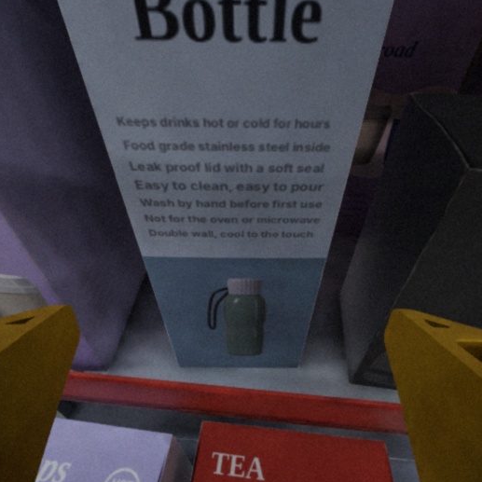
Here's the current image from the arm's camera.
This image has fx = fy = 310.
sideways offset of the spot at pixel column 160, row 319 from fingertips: Left by 0.068 metres
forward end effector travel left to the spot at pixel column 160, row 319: 0.115 metres
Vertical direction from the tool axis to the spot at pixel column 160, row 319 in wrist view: Down
